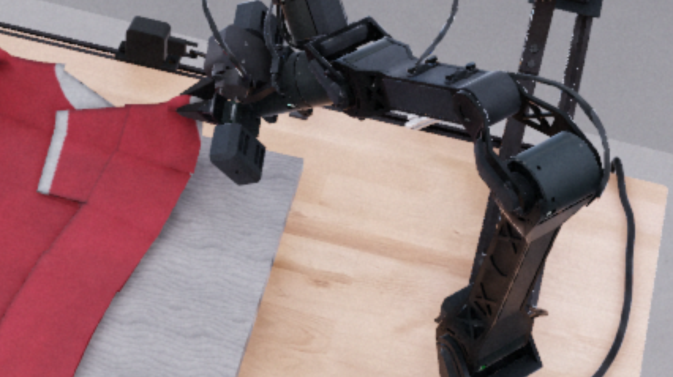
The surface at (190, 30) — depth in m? 3.08 m
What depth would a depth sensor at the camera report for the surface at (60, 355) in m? 1.52 m
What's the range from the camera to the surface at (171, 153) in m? 1.65 m
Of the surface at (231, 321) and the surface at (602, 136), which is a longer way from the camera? the surface at (231, 321)
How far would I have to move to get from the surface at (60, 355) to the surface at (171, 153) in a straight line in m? 0.25 m
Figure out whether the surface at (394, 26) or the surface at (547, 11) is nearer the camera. the surface at (547, 11)
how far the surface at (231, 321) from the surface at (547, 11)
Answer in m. 0.45 m
